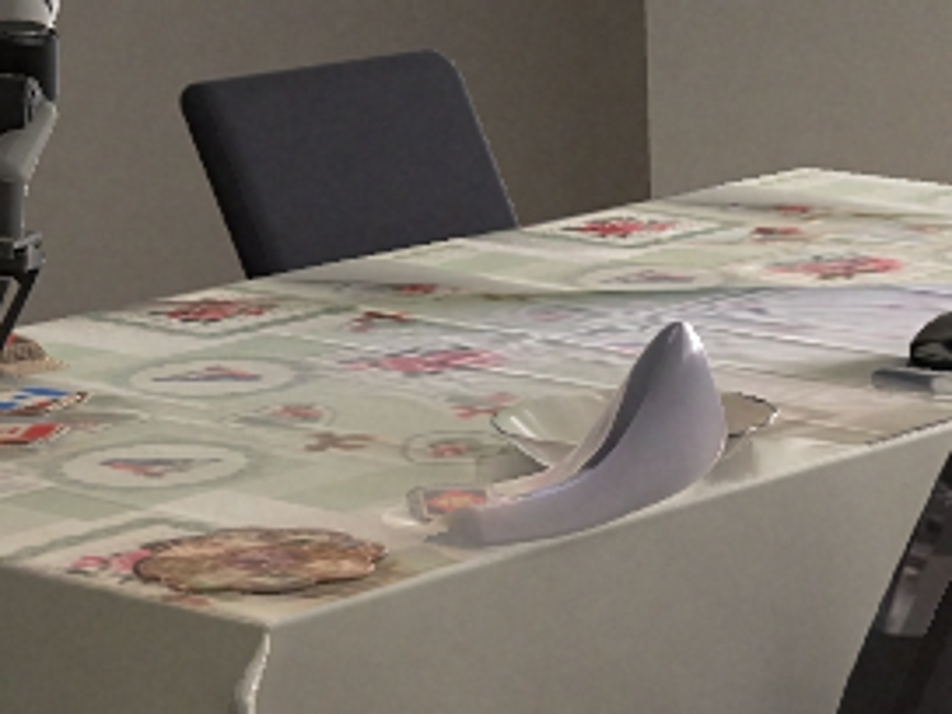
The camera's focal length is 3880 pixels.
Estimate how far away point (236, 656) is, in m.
2.668
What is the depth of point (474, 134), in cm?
451.3
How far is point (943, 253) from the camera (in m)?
4.003
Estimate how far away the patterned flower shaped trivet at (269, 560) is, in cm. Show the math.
Physical size ≈ 17.4 cm
Edges: (136, 560), (378, 560)
Size in the image = 378 - 136 = 242 px
Depth = focal length * physical size / size in the image = 3880 * 17.4 / 242 = 279.0 cm
